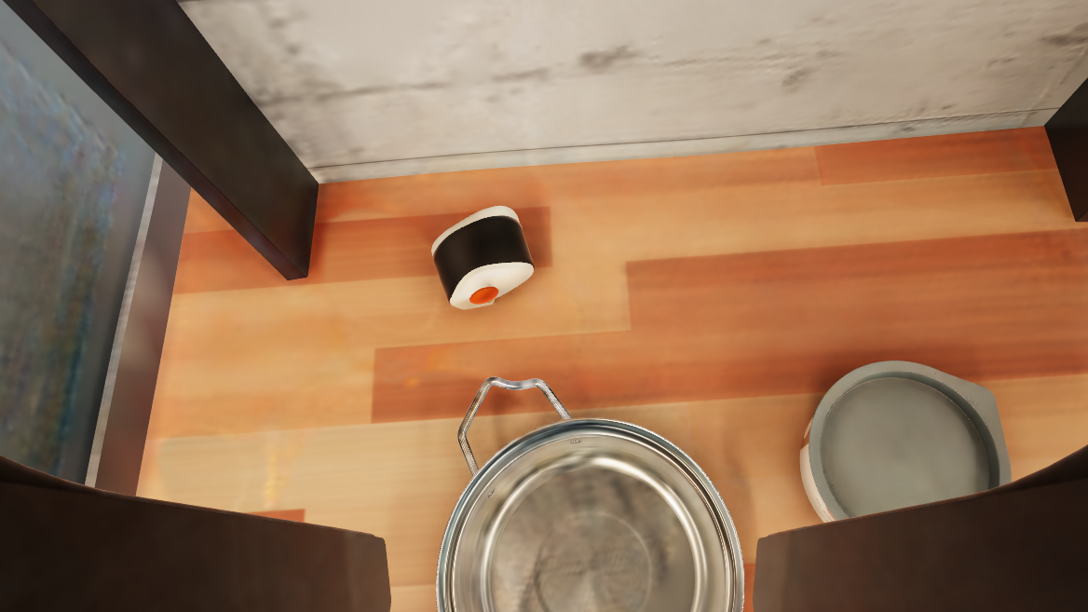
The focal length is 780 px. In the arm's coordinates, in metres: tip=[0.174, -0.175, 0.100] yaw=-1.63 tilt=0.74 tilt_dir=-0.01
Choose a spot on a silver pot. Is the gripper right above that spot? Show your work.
Silver pot: pixel (612, 508)
Where the gripper would land: (610, 572)
Offset right in the picture ~ 0.001 m
Offset up in the picture ~ 0.022 m
Picture right, in the arm's axes = (cos(yaw), sin(yaw)) = (cos(-1.63), sin(-1.63)) = (-0.059, -0.998)
Picture up, in the arm's axes = (-sin(yaw), cos(yaw)) = (0.998, -0.059)
Move = offset right * picture right + offset up * picture up = 0.001 * (-0.059, -0.998) + 0.022 * (0.998, -0.059) = (0.022, -0.002) m
New position = tip + move = (0.174, -0.175) + (0.022, -0.002) = (0.196, -0.177) m
Length of the move = sqrt(0.022**2 + (-0.002)**2) = 0.022 m
Lined up (within 0.02 m)? 0.022 >= 0.02, so no
